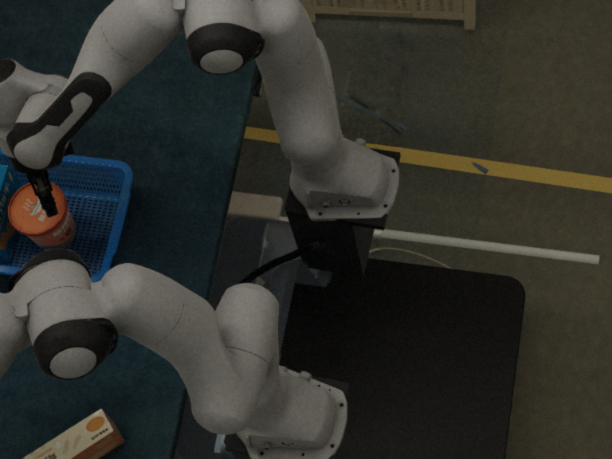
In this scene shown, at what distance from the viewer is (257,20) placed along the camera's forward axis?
1.90m

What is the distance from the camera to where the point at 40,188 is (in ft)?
7.33

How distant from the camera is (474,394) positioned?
9.343 feet

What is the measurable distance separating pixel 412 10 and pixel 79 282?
1.91 m

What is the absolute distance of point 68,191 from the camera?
2559 millimetres

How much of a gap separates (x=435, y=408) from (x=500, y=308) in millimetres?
294

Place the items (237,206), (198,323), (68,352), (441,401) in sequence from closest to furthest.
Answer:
1. (68,352)
2. (198,323)
3. (441,401)
4. (237,206)

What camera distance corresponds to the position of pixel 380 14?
11.450ft

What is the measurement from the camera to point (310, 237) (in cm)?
260.7

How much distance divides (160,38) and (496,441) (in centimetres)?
137.1

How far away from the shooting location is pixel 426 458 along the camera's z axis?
2800 mm

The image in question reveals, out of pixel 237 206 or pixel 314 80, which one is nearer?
pixel 314 80

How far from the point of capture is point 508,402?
2.83m

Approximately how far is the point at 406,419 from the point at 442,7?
1.23 m

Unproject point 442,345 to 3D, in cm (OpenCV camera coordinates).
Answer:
(32.8, 27.8, 290.6)

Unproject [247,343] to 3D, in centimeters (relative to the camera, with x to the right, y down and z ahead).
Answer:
(-9.5, 18.4, 196.1)

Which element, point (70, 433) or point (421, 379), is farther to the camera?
point (421, 379)
